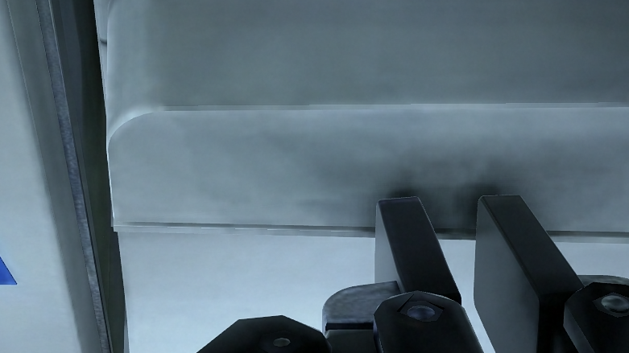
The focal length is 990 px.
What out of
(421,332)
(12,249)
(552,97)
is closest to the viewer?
(421,332)

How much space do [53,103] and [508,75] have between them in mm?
147

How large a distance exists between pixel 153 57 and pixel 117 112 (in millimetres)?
11

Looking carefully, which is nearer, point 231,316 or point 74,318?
point 231,316

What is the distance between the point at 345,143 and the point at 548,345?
0.149ft

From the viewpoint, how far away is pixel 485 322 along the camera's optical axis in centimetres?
16.7

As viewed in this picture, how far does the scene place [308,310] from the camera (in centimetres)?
24.2

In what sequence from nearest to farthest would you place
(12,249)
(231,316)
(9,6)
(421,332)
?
1. (421,332)
2. (9,6)
3. (231,316)
4. (12,249)

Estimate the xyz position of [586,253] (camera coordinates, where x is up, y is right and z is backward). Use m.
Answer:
(-0.019, 0.065, -0.239)

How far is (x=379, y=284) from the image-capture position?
14.4cm

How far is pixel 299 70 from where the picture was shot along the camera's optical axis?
15.9 cm

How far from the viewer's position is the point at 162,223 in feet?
0.568

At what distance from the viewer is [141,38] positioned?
0.161 meters

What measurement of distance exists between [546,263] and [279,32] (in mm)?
58

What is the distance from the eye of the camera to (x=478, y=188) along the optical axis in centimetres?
17.2

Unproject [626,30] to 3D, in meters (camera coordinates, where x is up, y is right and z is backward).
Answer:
(0.025, 0.054, -0.173)

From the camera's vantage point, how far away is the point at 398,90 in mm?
158

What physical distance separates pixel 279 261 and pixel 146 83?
0.251 feet

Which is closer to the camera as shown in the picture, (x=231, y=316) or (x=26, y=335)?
(x=231, y=316)

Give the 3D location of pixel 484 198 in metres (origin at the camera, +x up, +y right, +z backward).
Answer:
(-0.004, 0.028, -0.167)

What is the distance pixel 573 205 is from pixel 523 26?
0.033 m

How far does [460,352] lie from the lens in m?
0.116
